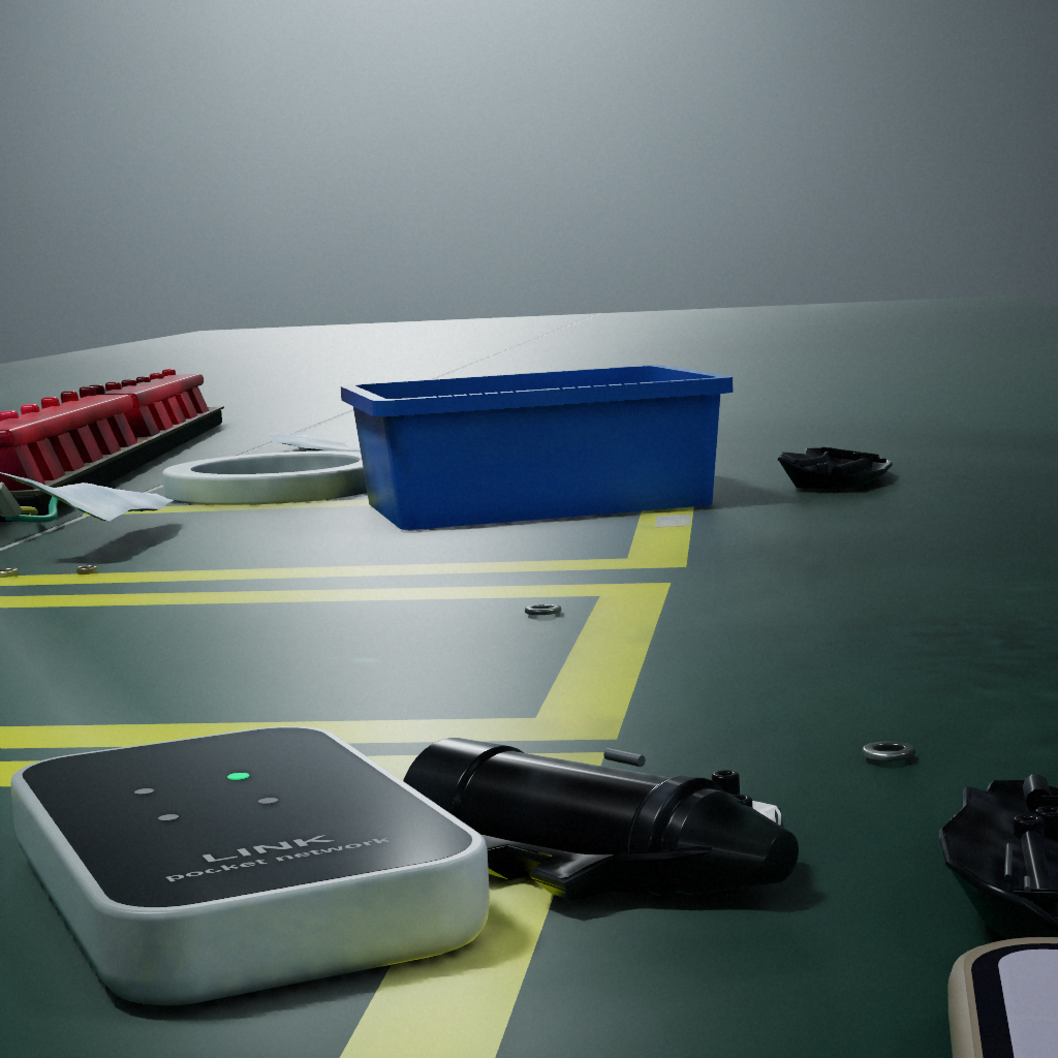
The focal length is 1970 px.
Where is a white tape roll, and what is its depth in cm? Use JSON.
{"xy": [267, 485], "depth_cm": 84.7}
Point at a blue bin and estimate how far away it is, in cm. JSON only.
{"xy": [656, 424], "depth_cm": 76.3}
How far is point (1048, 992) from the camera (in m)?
0.24
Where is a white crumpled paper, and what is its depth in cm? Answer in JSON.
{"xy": [109, 505], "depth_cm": 73.4}
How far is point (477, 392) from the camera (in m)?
0.84
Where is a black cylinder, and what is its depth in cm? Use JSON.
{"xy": [597, 819], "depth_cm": 32.4}
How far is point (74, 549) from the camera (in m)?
0.75
